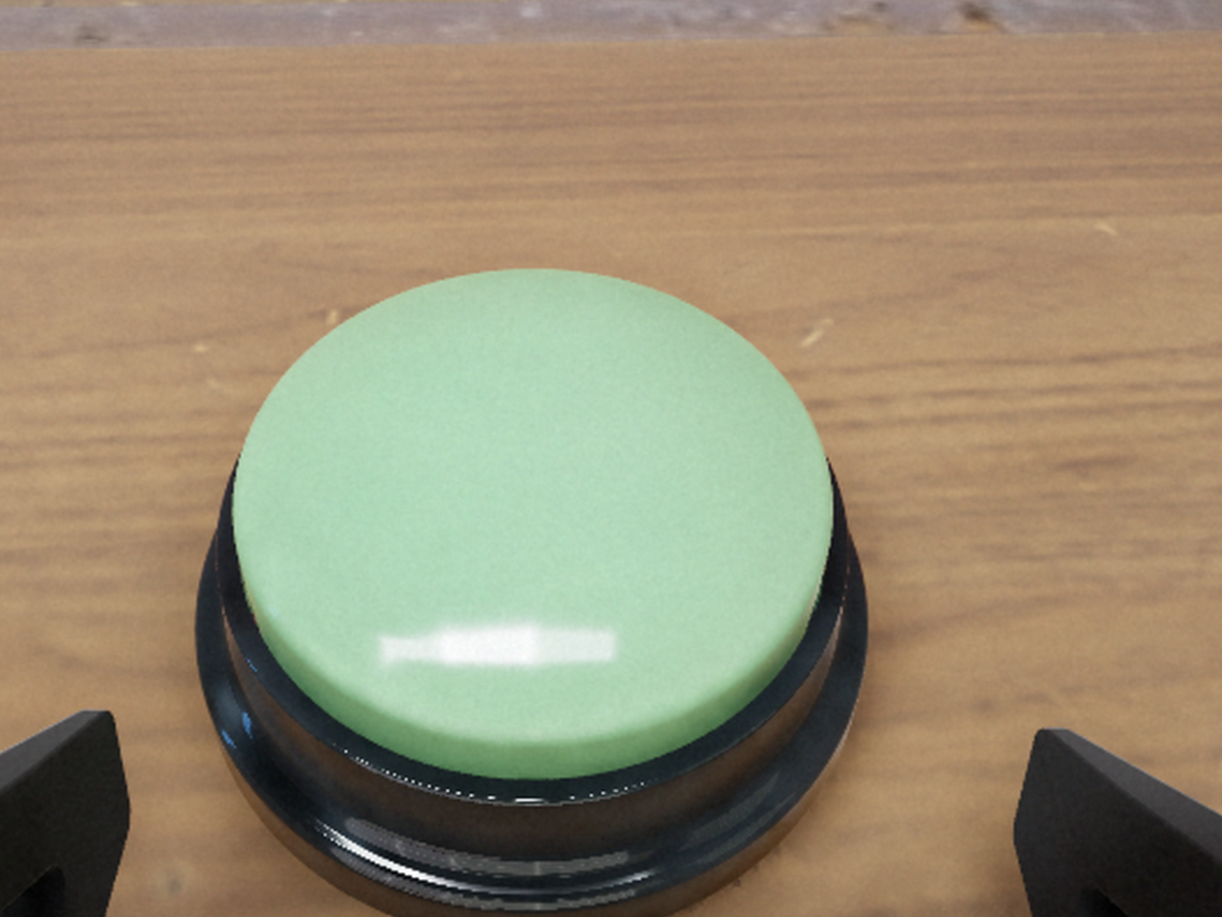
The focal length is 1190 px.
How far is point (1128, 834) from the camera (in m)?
0.10
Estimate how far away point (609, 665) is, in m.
0.12
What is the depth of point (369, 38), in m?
0.26
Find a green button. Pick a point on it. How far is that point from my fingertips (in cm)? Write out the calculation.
Where the fingertips would meet: pixel (575, 768), depth ≈ 11.7 cm
Green button: pixel (598, 661), depth ≈ 12.0 cm
Forward = object depth - fingertip depth = 12.0 - 11.7 = 0.3 cm
Right of the fingertips ≈ 0.2 cm
Down from the fingertips ≈ -1.0 cm
Total distance = sqrt(forward^2 + right^2 + down^2) = sqrt(0.3^2 + 0.2^2 + (-1.0)^2) = 1.1 cm
